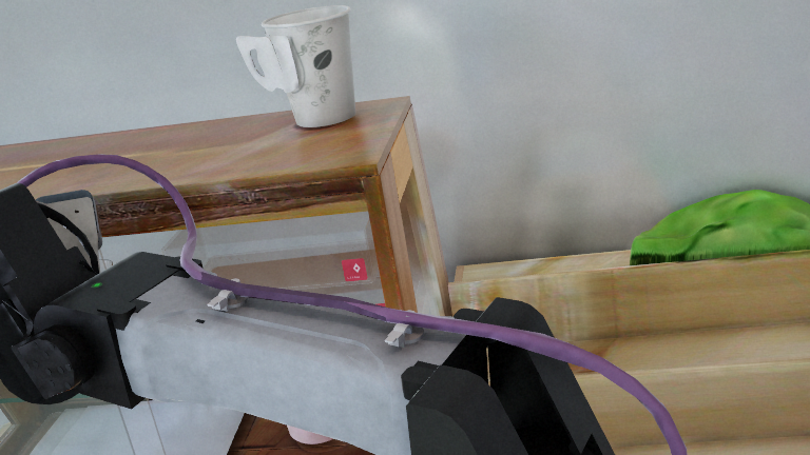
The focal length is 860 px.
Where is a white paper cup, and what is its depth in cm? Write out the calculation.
Location: (311, 72)
Edge pixels: (293, 11), (298, 125)
Apparent span = √((298 − 293)² + (125 − 11)²) = 114 px
Real span ≈ 10.3 cm
Depth = focal length × real span / apparent span = 860 × 10.3 / 114 = 77.7 cm
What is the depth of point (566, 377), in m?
0.402
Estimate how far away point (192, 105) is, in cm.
96.0
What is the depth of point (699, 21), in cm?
86.0
